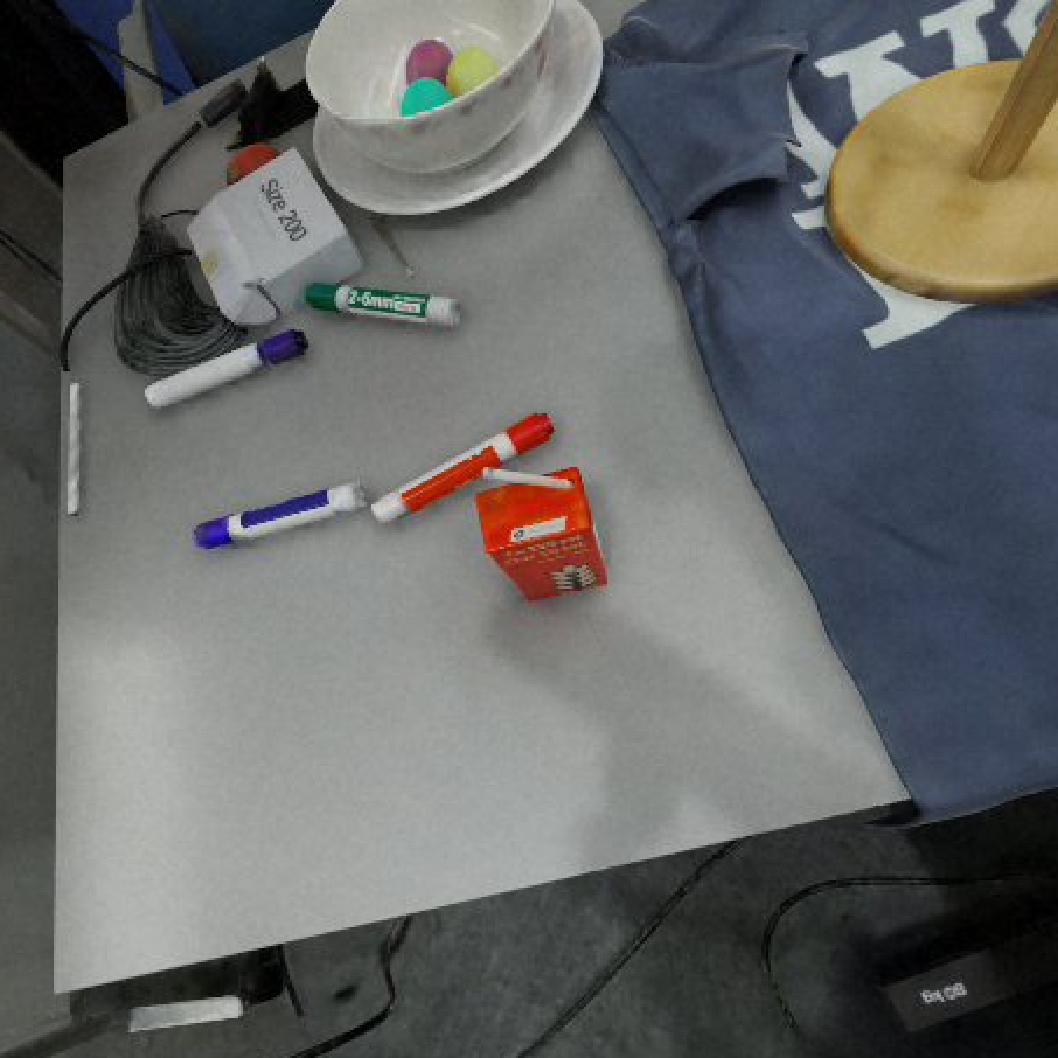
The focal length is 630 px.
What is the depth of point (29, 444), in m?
1.230
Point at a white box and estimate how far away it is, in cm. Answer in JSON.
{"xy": [258, 225], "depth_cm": 48.0}
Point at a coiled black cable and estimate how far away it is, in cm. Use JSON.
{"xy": [171, 295], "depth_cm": 52.0}
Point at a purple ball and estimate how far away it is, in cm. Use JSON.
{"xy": [423, 61], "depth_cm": 45.9}
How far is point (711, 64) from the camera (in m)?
0.423
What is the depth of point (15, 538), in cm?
113.1
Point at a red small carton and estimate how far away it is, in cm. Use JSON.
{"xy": [529, 540], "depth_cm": 28.2}
